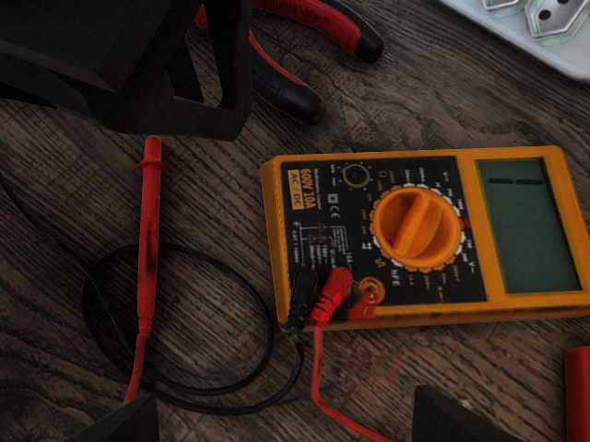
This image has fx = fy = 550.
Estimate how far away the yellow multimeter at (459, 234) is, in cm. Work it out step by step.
Real size ≈ 12.7 cm
Endpoints: (269, 246), (587, 227)
Size in pixels = √((587 - 269)² + (246 - 227)²) = 319 px
Distance = focal length × real size / size in pixels = 550 × 12.7 / 319 = 21.9 cm
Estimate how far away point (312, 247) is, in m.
0.21
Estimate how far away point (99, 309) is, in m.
0.23
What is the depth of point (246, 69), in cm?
17.3
